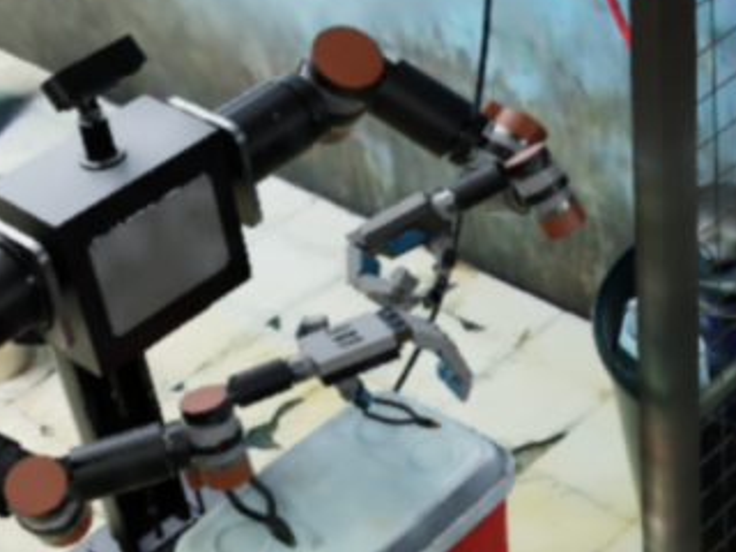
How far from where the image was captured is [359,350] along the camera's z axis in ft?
7.636

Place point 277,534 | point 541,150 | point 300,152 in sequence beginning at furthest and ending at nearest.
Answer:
point 300,152 > point 541,150 > point 277,534

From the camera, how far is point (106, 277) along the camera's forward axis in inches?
100.35

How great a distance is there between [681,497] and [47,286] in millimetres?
951

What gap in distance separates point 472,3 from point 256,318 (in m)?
1.031

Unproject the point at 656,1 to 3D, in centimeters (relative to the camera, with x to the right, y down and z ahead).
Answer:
(28.7, -27.3, 171.1)

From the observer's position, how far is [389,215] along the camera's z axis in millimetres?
2571

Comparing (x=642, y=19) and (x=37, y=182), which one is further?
(x=37, y=182)

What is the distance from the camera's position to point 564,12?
371.6 centimetres

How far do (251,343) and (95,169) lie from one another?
1.835 metres

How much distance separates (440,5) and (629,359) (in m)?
1.258

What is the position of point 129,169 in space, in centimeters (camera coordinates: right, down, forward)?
(-34.6, -15.6, 255.0)

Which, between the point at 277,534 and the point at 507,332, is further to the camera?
the point at 507,332

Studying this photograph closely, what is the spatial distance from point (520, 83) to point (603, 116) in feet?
0.802

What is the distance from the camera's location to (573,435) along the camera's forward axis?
3916mm

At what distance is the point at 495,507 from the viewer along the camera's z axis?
2.467m

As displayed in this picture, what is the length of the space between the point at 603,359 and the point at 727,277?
1.072ft

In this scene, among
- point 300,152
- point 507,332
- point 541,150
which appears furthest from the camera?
point 507,332

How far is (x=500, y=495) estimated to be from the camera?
243.4cm

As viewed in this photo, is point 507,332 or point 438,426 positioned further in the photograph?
point 507,332

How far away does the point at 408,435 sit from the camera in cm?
250.3

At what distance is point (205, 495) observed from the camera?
338.5 cm

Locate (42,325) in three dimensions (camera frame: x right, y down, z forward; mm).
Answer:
(-468, 72, 2532)
